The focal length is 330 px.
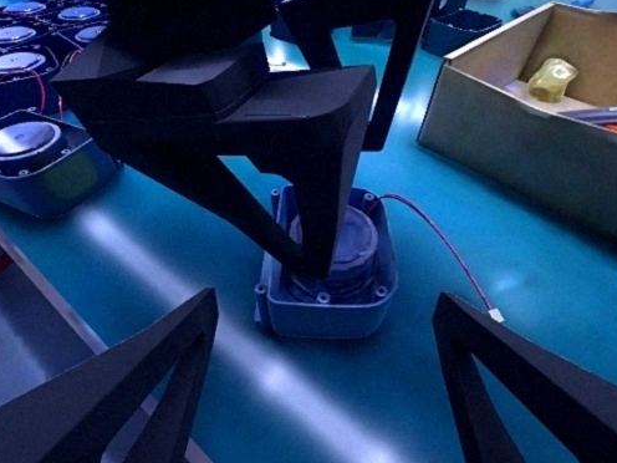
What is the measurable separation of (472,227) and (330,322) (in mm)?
130

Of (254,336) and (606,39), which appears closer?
(254,336)

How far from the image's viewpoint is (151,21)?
80 mm

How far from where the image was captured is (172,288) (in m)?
0.184

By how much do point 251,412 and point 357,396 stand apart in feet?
0.157

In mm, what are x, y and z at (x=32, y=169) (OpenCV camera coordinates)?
(-179, -40, 213)

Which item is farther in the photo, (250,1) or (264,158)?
(250,1)

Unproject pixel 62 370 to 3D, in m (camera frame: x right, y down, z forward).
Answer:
(-0.659, 0.373, 0.875)

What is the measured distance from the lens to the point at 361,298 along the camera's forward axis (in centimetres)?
16.6

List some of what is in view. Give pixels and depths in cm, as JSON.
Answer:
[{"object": "dark housing", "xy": [291, 308], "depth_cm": 14.0}]

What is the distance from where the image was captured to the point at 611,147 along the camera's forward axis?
0.176 metres

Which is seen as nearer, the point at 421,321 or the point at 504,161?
the point at 421,321

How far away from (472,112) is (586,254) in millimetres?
118

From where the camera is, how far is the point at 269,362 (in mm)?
157

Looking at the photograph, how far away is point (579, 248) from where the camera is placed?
20.7cm

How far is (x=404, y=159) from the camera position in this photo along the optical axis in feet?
0.877

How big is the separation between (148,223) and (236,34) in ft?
0.519

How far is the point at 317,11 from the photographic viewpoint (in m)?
0.141
